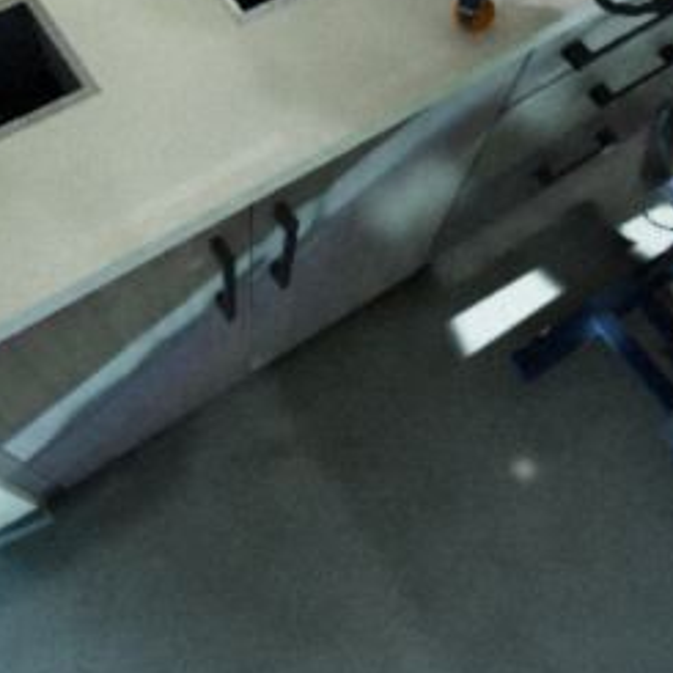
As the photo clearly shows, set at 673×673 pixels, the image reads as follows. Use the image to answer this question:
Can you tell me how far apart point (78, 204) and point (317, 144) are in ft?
0.94

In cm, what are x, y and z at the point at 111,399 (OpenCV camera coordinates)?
(-37.4, 10.4, 124.8)

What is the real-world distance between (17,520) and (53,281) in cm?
81.0

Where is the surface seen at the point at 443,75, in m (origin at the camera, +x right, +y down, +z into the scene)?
(0.136, -0.333, 0.954)

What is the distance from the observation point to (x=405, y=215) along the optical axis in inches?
54.09

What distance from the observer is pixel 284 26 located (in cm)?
95.3

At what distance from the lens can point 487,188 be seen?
61.25 inches

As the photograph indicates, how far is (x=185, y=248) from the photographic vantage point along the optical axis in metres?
0.94

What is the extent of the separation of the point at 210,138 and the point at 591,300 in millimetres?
1157

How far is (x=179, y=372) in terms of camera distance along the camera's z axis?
4.421 feet

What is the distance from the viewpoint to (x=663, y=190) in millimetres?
999

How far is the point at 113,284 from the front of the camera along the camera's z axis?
900mm

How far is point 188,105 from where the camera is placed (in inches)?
35.36
